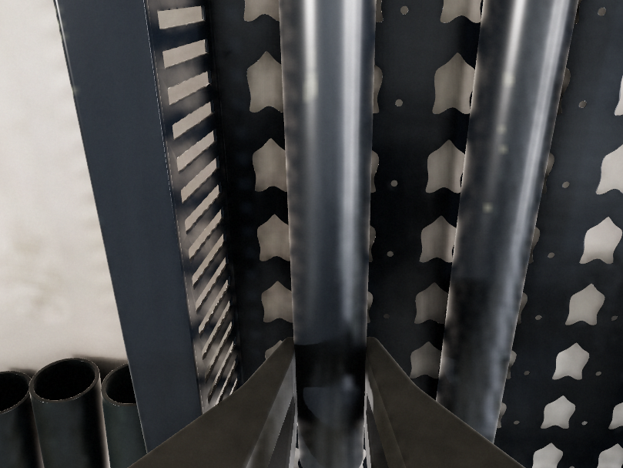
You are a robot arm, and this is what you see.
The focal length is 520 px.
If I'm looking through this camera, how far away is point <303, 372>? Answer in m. 0.121 m
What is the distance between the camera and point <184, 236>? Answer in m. 0.104 m
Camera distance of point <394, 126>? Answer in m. 0.120 m
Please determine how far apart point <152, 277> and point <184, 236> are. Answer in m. 0.010 m
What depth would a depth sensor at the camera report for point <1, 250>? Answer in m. 0.141 m
